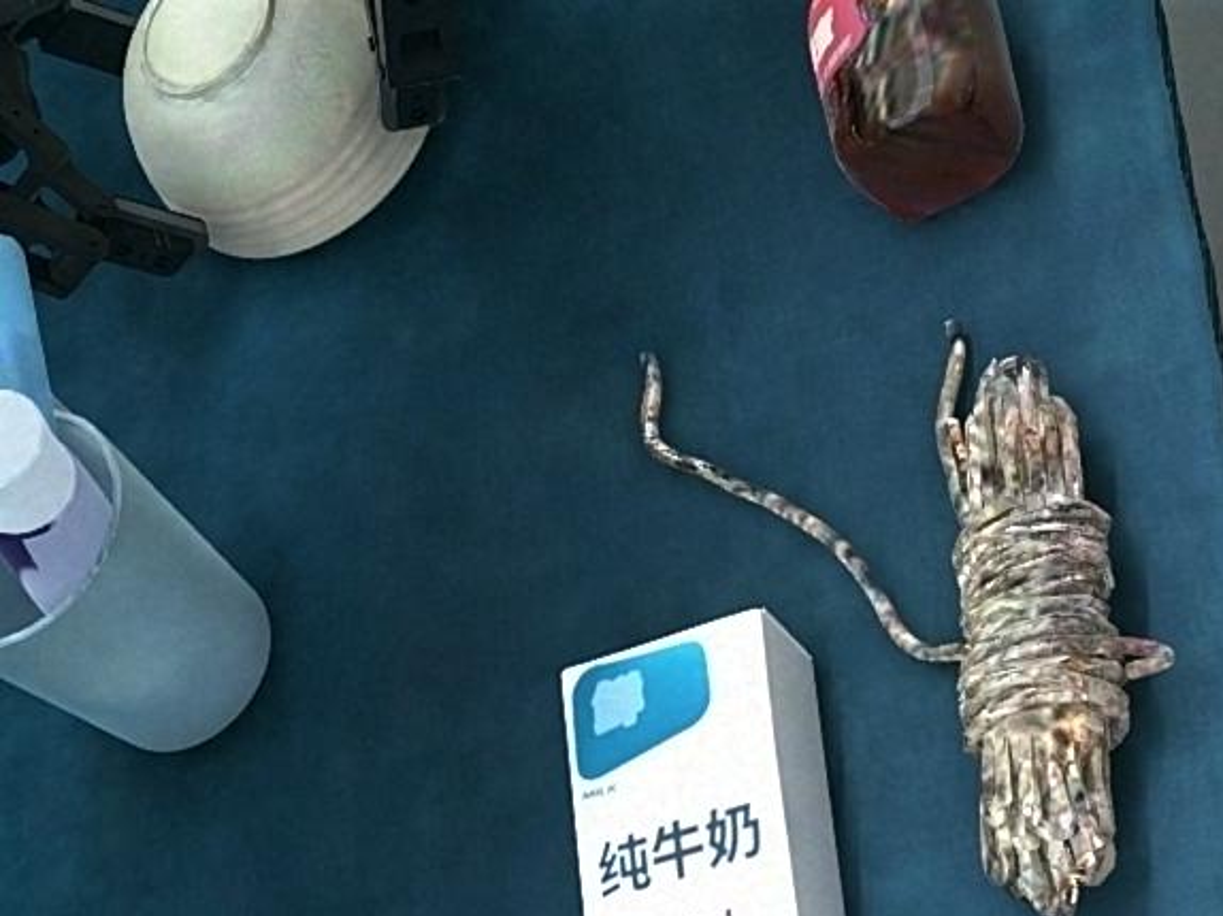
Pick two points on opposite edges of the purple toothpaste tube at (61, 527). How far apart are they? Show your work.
Real size ≈ 3.8 cm
Opposite edges: (21, 585), (93, 481)
Size in the image = √((93 - 21)² + (585 - 481)²) = 126 px
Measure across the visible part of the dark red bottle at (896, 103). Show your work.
Real size ≈ 5.9 cm
Opposite edges: (826, 119), (1013, 78)
Size in the image = √((1013 - 826)² + (119 - 78)²) = 191 px
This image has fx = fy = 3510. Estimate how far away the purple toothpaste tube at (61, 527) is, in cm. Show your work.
Depth = focal length · real size / size in the image = 3510 · 3.8 / 126 = 105.9 cm
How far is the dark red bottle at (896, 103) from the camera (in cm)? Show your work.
Depth = focal length · real size / size in the image = 3510 · 5.9 / 191 = 108.4 cm
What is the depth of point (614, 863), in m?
1.001
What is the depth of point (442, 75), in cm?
111.3
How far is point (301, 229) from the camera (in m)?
1.182
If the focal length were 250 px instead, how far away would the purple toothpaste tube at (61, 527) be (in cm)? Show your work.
Depth = focal length · real size / size in the image = 250 · 3.8 / 126 = 7.5 cm
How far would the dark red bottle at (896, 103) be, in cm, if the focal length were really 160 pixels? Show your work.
Depth = focal length · real size / size in the image = 160 · 5.9 / 191 = 4.9 cm
